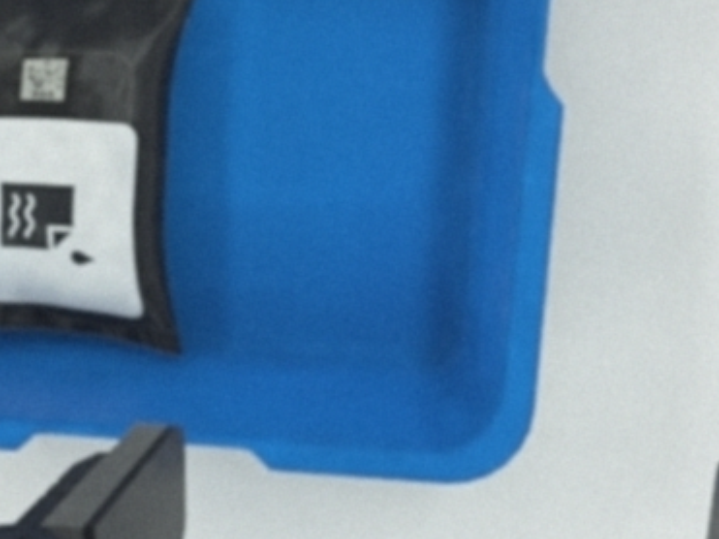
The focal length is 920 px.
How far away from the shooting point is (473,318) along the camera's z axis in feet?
1.070

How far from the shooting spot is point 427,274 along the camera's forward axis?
1.140ft

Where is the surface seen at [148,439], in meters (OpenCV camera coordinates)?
(-0.031, 0.025, 0.140)

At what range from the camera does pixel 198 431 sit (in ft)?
0.956

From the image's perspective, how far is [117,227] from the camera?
0.326 m

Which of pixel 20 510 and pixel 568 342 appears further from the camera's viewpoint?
pixel 20 510

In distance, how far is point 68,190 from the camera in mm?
322

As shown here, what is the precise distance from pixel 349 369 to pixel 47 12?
15.9 centimetres

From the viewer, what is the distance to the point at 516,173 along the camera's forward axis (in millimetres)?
280

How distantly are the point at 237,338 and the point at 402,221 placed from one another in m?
0.077

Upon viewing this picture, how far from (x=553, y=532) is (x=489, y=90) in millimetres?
173

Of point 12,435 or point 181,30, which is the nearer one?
point 12,435

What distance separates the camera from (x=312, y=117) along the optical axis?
345 millimetres

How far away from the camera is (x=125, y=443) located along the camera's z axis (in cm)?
13.9

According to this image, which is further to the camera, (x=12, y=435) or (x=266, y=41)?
(x=266, y=41)

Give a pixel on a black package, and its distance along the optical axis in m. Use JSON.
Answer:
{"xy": [26, 237], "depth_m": 0.325}

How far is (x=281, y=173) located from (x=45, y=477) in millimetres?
153

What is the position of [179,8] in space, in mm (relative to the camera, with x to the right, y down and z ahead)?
(-61, -89, 329)
